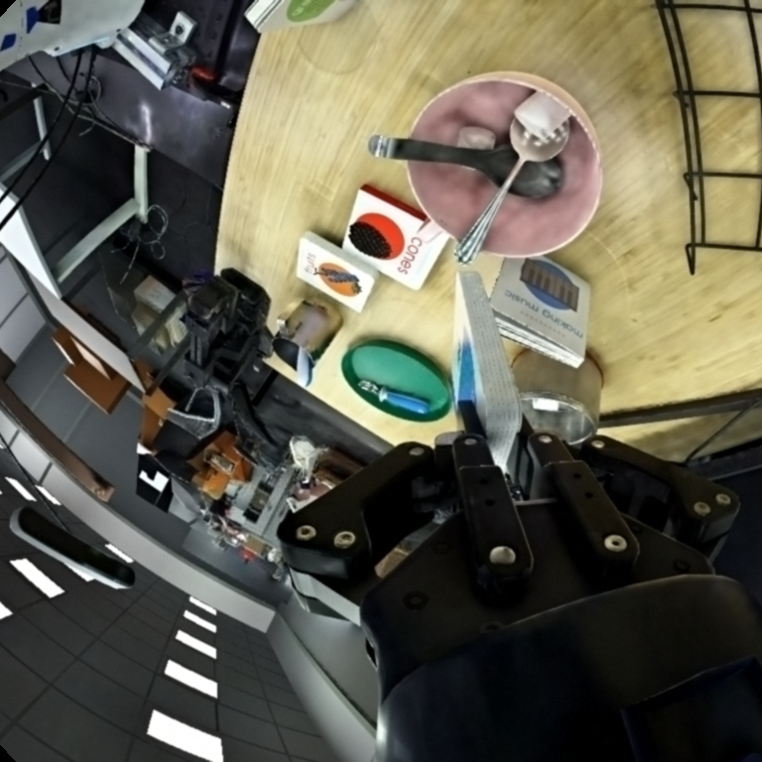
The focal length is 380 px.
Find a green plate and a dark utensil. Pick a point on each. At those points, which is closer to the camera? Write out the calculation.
Green plate: at (395, 363), depth ≈ 56.2 cm
Dark utensil: at (484, 161), depth ≈ 24.9 cm
Depths: 24.9 < 56.2
Answer: dark utensil
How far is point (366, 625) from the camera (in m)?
0.063
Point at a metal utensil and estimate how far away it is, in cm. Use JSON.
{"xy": [521, 145], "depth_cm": 23.6}
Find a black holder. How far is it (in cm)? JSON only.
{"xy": [677, 72], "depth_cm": 12.9}
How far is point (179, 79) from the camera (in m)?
0.295
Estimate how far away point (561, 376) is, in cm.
37.4
